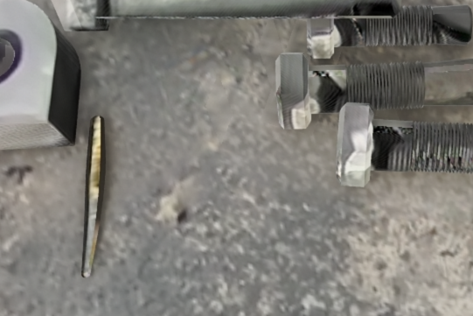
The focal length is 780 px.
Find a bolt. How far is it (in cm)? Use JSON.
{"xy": [323, 42], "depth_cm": 75.3}
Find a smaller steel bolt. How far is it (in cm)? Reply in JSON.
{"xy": [469, 142], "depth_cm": 70.7}
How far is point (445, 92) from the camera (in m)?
0.736
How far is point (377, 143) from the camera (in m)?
0.705
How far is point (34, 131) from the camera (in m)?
0.751
